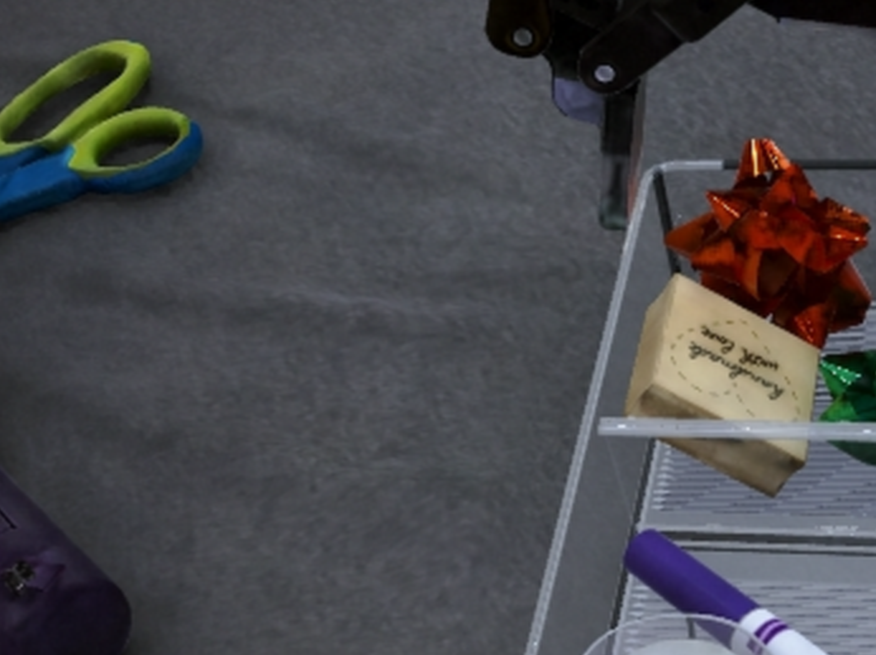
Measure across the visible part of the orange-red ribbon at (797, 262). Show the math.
Real size ≈ 6.1 cm
Edge pixels: (708, 192), (865, 316)
Size in the image = √((865 − 708)² + (316 − 192)²) = 200 px
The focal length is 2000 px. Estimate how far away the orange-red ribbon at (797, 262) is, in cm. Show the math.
Distance from the camera = focal length × real size ÷ size in the image = 2000 × 6.1 ÷ 200 = 61.0 cm
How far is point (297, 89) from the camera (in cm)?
77.5
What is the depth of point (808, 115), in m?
0.72
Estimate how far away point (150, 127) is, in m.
0.76
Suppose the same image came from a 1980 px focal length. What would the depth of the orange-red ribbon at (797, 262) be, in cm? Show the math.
Distance from the camera = focal length × real size ÷ size in the image = 1980 × 6.1 ÷ 200 = 60.4 cm
